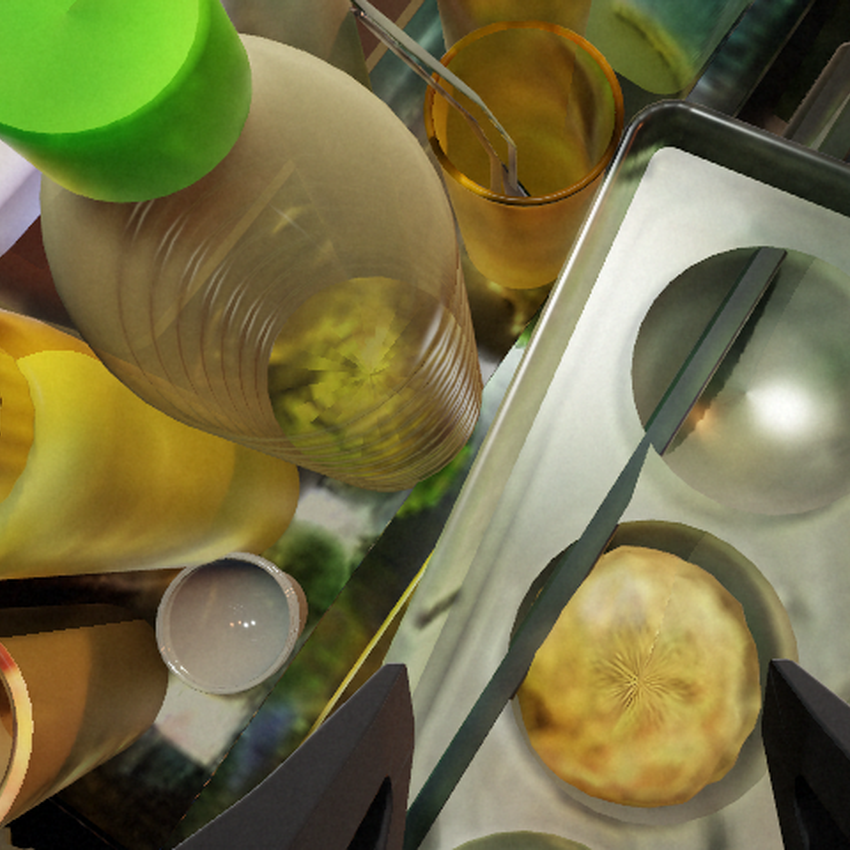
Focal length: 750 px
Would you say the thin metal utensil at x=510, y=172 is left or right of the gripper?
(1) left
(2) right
1
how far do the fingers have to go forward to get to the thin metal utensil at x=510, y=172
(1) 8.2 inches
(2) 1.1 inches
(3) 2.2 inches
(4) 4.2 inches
1
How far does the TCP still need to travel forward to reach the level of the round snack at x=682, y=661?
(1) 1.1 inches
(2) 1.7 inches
2
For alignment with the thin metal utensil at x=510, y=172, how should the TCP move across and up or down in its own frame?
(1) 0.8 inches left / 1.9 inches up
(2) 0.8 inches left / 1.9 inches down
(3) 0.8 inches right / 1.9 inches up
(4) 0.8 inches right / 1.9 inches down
1
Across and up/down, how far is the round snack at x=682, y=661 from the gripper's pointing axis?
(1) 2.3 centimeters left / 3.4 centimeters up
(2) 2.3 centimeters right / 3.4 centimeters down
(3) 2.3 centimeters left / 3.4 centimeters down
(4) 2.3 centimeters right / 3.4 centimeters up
2
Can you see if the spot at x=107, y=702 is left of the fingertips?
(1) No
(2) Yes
2
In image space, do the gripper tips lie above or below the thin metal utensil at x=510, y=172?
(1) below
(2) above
1
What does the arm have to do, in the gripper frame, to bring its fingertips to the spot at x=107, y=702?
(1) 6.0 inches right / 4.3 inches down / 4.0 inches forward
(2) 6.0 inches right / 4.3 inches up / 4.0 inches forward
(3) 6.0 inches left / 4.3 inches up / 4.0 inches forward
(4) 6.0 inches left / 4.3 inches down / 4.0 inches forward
4
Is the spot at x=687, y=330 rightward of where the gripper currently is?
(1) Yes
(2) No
1
